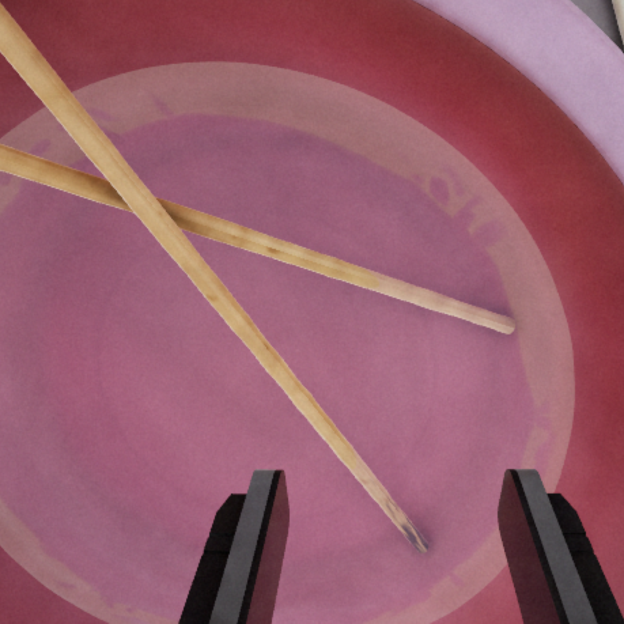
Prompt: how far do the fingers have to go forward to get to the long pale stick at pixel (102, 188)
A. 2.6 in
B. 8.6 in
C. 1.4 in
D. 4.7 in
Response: D

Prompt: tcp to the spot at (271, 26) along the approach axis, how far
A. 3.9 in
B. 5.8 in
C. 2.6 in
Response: B

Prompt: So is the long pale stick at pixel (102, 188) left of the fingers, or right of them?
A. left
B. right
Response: A

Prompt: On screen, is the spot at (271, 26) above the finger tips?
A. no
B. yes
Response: B

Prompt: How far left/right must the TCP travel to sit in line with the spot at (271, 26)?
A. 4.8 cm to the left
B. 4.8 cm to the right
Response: A

